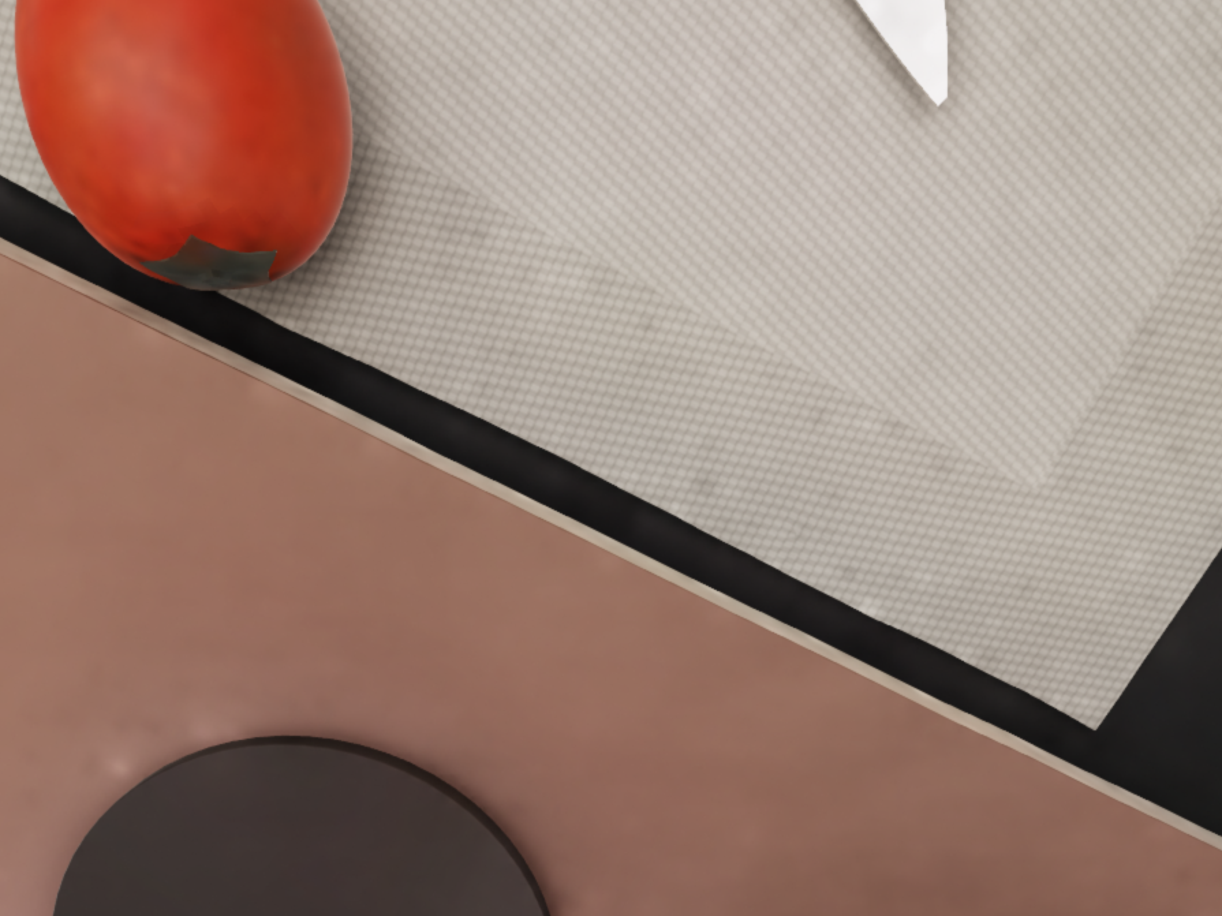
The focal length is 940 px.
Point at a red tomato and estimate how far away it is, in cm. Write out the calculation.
Position in the image: (217, 189)
Edge pixels: (30, 129), (330, 29)
Size in pixels = sqrt((330 - 30)^2 + (129 - 29)^2) = 316 px
Actual size ≈ 4.9 cm
Depth = focal length * actual size / size in pixels = 940 * 4.9 / 316 = 14.6 cm
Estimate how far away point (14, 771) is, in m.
0.18
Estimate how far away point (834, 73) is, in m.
0.19
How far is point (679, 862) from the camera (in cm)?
18.2
